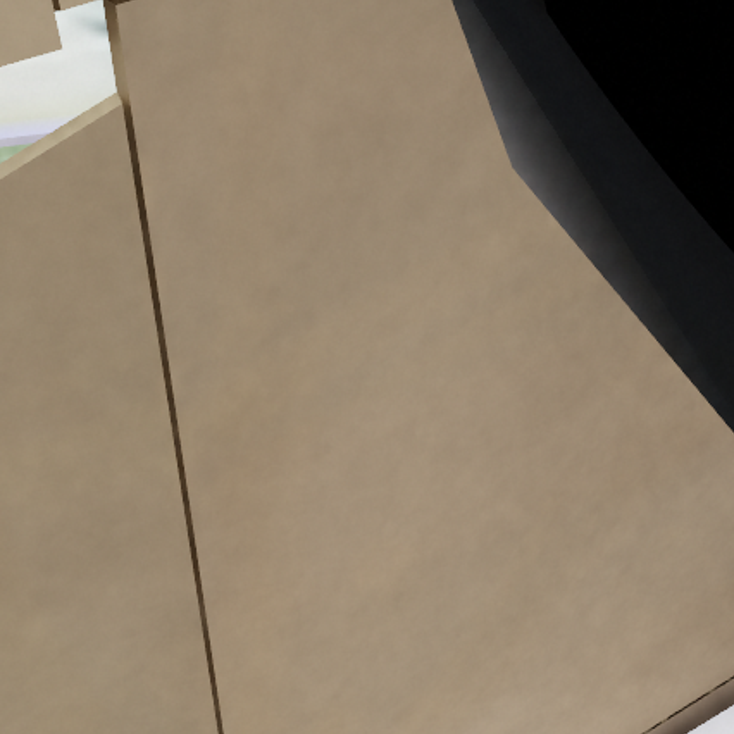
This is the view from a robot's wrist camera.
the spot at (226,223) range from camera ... 0.131 m.
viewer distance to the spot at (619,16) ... 0.025 m.
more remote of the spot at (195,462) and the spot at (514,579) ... The spot at (514,579).
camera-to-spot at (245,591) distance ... 0.157 m.
